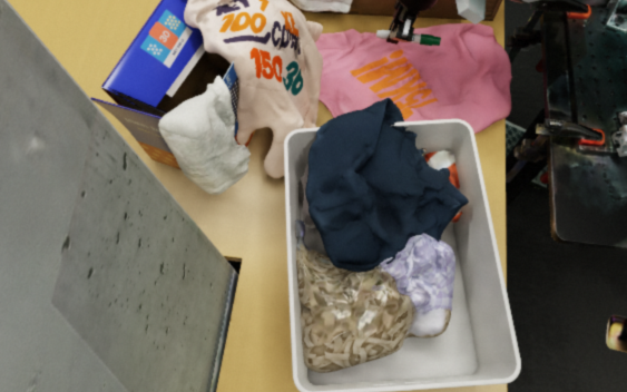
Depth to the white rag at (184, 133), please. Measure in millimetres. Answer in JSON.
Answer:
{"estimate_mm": 691}
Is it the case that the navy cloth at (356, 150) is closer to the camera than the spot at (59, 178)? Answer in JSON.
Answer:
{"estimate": false}
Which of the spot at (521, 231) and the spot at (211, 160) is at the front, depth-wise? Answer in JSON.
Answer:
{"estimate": "spot at (211, 160)"}
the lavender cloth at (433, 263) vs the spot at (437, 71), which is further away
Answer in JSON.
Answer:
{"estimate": "spot at (437, 71)"}
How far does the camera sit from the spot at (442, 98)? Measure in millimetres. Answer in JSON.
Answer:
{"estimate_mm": 955}
